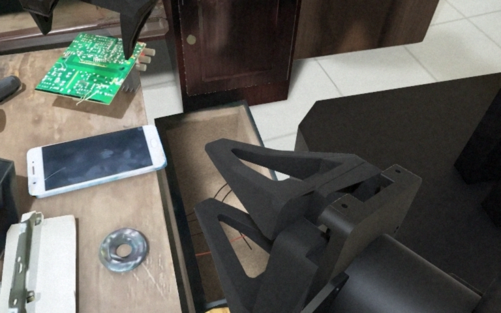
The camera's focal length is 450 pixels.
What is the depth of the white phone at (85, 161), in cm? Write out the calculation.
Physical size ≈ 14.6 cm
Opposite edges: (28, 175), (161, 144)
Apparent size = √((161 − 28)² + (175 − 144)²) = 137 px
Distance from the camera = focal length × physical size ÷ apparent size = 450 × 14.6 ÷ 137 = 48.0 cm
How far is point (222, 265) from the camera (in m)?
0.234
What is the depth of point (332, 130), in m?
0.929
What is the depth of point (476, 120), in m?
0.965
